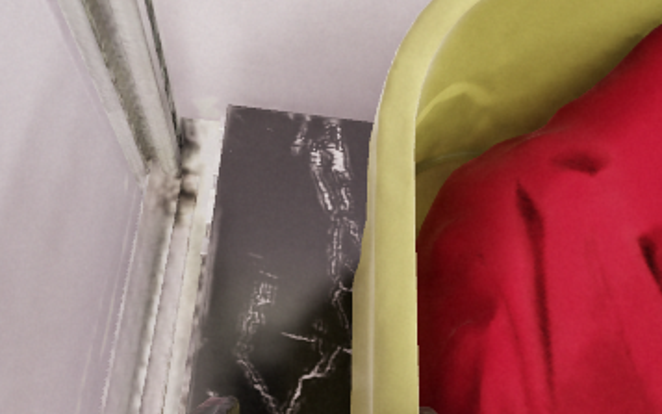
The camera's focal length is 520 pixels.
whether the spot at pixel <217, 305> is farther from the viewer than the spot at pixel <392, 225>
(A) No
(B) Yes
(B)
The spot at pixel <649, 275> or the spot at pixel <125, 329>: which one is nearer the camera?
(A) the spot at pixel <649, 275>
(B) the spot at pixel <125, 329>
(A)
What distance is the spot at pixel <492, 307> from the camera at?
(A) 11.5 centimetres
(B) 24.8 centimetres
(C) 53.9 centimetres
(A)
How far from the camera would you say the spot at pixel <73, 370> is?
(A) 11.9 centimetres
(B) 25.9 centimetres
(B)
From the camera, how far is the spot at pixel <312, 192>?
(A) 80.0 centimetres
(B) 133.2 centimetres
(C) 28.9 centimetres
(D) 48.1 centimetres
(C)
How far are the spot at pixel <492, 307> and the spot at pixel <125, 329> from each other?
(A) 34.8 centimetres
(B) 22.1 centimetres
(B)
